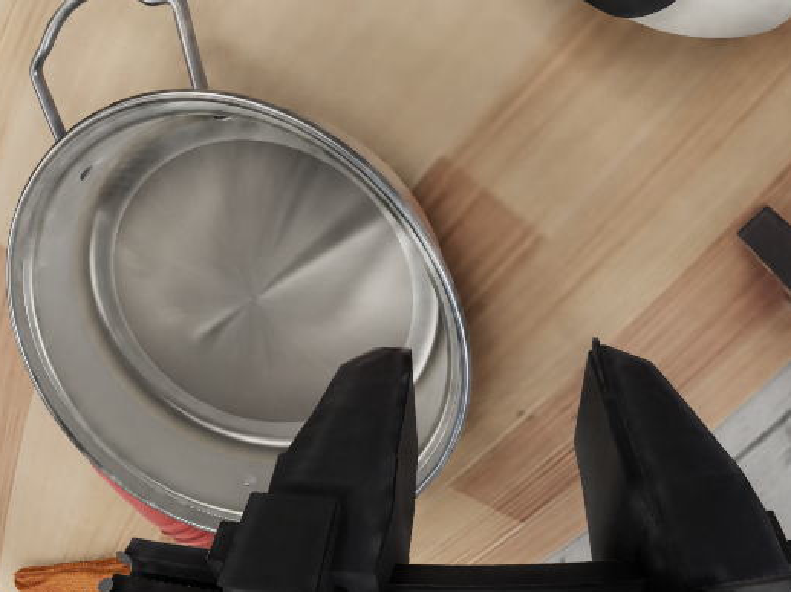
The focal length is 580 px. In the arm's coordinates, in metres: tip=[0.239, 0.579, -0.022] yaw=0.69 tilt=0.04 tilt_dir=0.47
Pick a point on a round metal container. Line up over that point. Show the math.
Round metal container: pixel (156, 273)
Spot straight below the gripper: (479, 295)
Gap right in the image ≈ -0.077 m
Gap up in the image ≈ 0.010 m
Image right, in the arm's axes = (cos(yaw), sin(yaw)) = (cos(0.69), sin(0.69)) = (0.771, 0.637)
Image up, in the arm's axes = (-sin(yaw), cos(yaw)) = (-0.637, 0.771)
Move = gap right * image right + gap up * image up = -0.077 * (0.771, 0.637) + 0.010 * (-0.637, 0.771) = (-0.066, -0.041) m
Goal = tip + move = (0.239, 0.579) + (-0.066, -0.041) = (0.173, 0.538) m
Distance to move = sqrt((-0.066)^2 + (-0.041)^2) = 0.078 m
Lined up to begin with (within 0.02 m)? 0.078 >= 0.02, so no
